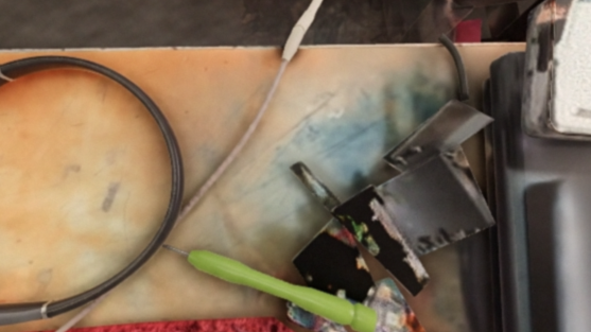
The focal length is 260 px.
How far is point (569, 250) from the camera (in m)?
0.14
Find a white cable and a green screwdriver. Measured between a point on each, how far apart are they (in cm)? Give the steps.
White cable: pixel (84, 311), depth ≈ 15.4 cm
Green screwdriver: pixel (203, 259), depth ≈ 15.3 cm
Difference in the image plane ≈ 7.6 cm
Depth difference = 15.4 - 15.3 = 0.1 cm
Total distance = sqrt(difference in the image plane^2 + depth difference^2) = sqrt(7.6^2 + 0.1^2) = 7.6 cm
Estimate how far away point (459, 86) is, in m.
0.17
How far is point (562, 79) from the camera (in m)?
0.13
